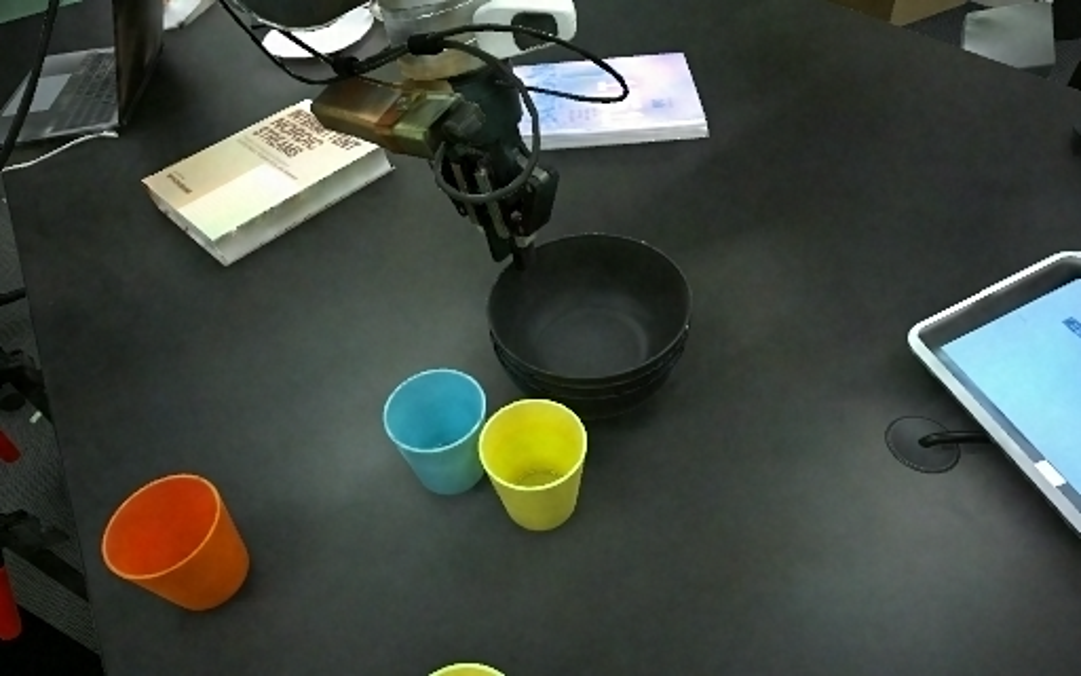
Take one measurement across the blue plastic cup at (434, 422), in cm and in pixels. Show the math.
True size: about 9.6 cm
Opposite edges: (434, 370), (434, 492)
Size in pixels = 492 - 370 = 122 px
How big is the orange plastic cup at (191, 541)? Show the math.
True size: about 10.1 cm
Opposite edges: (119, 507), (248, 569)
Size in pixels = sqrt((248 - 119)^2 + (569 - 507)^2) = 143 px
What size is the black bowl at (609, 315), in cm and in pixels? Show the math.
True size: about 17.3 cm
Opposite edges: (485, 309), (691, 309)
Size in pixels = 691 - 485 = 206 px
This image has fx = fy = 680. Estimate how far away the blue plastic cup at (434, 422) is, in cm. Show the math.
Distance = focal length * true size / size in pixels = 680 * 9.6 / 122 = 53.5 cm
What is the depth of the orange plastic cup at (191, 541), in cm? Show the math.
Distance = focal length * true size / size in pixels = 680 * 10.1 / 143 = 48.0 cm
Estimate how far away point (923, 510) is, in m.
0.519
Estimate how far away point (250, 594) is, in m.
0.514
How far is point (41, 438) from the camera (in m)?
1.573
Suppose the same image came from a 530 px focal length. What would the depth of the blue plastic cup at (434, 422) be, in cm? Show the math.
Distance = focal length * true size / size in pixels = 530 * 9.6 / 122 = 41.7 cm
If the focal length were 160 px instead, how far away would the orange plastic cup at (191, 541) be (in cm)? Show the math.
Distance = focal length * true size / size in pixels = 160 * 10.1 / 143 = 11.3 cm
